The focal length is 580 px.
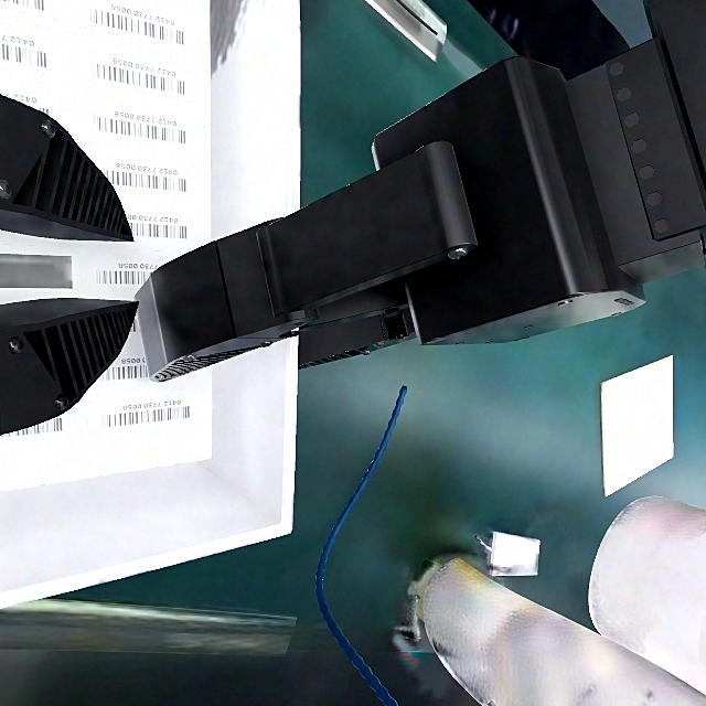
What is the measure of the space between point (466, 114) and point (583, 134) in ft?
0.087

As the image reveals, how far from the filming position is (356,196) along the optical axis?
131mm

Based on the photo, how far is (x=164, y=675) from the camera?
0.285 meters

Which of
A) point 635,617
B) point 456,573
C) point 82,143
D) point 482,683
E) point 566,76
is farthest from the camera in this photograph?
point 566,76

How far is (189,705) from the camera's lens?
29.4cm

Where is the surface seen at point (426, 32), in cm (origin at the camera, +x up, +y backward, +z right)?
(17.7, -32.0, 4.0)

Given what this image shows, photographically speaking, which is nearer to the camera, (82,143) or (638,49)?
(638,49)

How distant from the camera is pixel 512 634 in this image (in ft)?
0.956

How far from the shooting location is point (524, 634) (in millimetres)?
287

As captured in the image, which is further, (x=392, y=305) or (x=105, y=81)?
(x=105, y=81)

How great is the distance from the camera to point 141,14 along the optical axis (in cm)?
19.2

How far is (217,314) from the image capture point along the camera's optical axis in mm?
154

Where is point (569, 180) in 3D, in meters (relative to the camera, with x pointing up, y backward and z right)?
(0.036, -0.123, 0.046)

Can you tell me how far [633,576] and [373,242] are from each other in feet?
0.713

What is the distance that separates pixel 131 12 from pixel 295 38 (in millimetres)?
56

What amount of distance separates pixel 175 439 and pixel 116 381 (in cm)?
3.1

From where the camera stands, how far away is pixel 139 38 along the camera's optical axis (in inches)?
7.59
